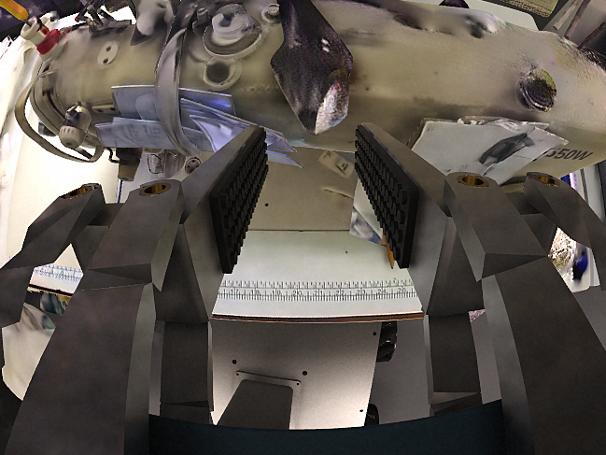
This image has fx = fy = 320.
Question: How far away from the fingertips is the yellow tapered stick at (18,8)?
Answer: 217mm in a straight line.

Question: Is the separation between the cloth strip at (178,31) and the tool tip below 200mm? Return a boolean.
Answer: True

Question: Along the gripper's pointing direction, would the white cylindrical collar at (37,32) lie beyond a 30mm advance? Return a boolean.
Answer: True

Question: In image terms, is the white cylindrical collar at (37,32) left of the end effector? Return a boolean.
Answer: True

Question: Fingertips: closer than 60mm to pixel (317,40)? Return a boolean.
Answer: False

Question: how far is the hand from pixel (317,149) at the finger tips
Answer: Looks like 271mm.

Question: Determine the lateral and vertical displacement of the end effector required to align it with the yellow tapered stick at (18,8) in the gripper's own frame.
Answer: It's 190mm left and 101mm up.

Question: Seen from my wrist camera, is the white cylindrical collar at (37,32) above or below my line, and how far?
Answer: 85mm up.

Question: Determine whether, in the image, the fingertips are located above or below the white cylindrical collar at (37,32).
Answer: In the image, the fingertips are below the white cylindrical collar at (37,32).

